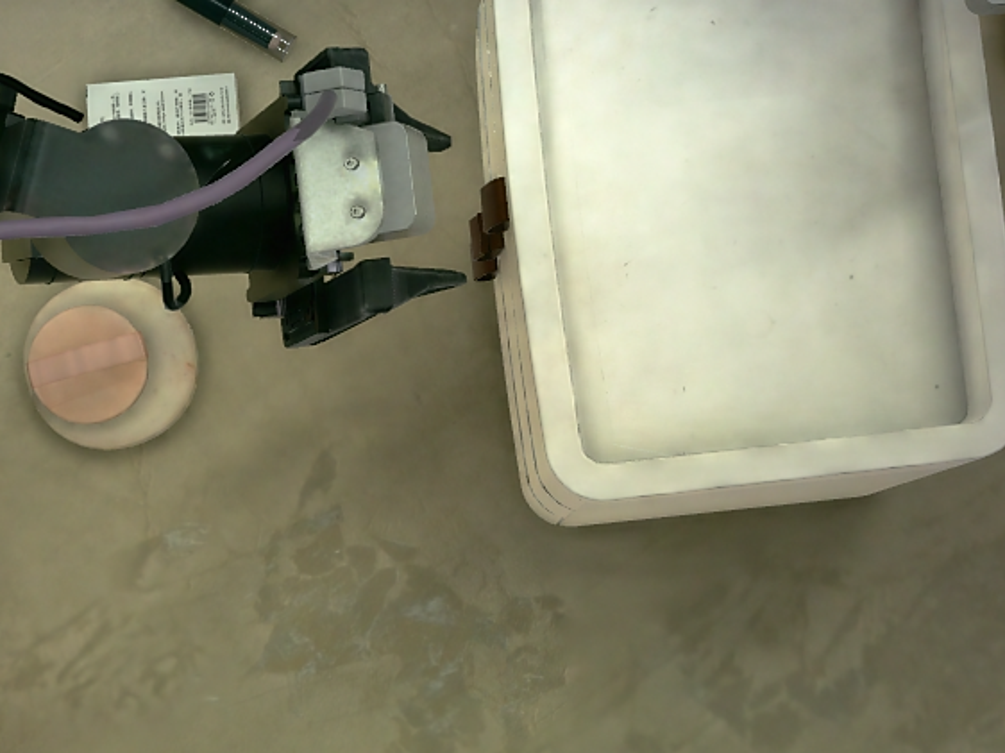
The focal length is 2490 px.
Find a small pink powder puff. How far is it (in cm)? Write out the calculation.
Pixel: (77, 372)
Edges: (27, 363), (148, 363)
Size in the image = 148 - 27 = 121 px
Real size: about 6.1 cm
Distance from the camera = focal length * real size / size in the image = 2490 * 6.1 / 121 = 125.5 cm
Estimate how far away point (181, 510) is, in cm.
128.2
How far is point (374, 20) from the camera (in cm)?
130.7
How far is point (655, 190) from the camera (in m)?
1.056
